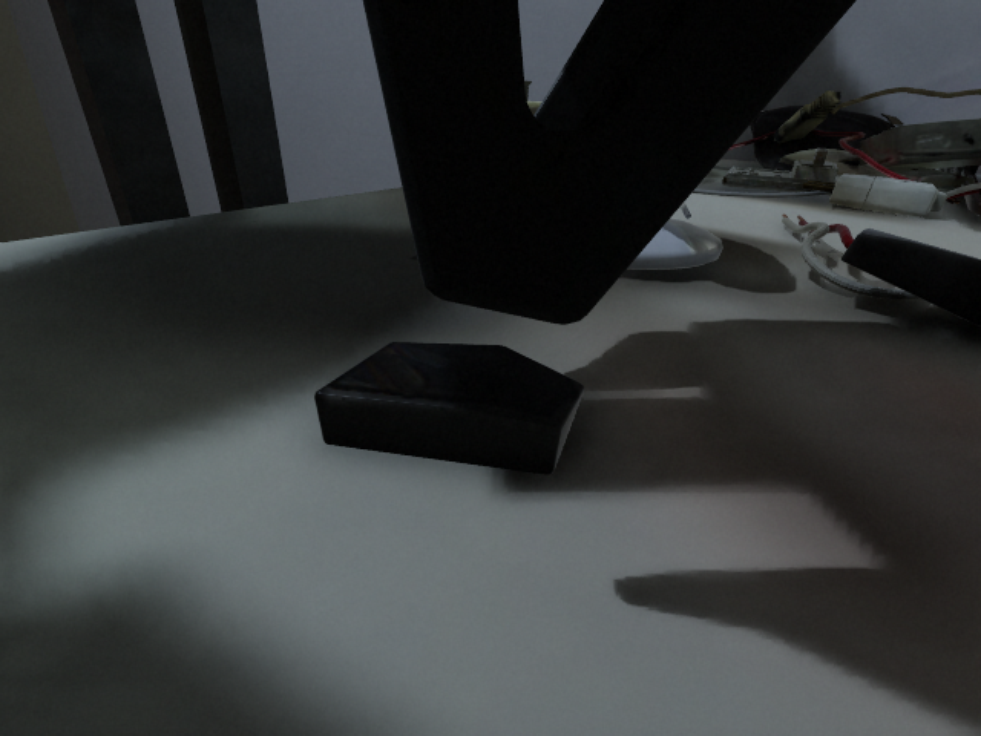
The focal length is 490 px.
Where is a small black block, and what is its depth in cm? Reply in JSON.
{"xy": [356, 411], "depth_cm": 7.8}
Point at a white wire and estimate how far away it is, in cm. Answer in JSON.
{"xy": [859, 290], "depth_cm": 15.7}
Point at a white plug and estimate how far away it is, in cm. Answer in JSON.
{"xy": [921, 198], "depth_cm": 28.4}
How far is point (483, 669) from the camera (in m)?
0.051
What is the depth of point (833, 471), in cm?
8.1
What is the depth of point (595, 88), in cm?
8.0
